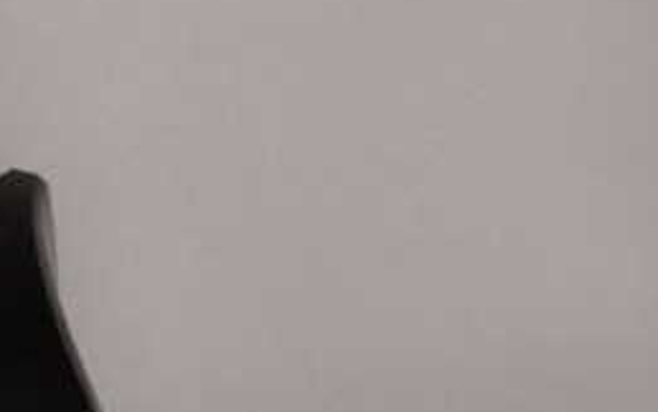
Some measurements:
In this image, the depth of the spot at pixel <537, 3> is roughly 23.4 centimeters.
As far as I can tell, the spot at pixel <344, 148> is 21.0 centimeters from the camera.
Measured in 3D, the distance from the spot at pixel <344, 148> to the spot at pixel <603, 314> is 6.5 centimeters.
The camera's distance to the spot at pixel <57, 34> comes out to 18.2 centimeters.
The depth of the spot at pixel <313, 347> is 20.5 centimeters.
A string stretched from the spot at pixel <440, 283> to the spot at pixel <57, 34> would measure 8.1 centimeters.
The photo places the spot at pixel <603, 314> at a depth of 24.0 centimeters.
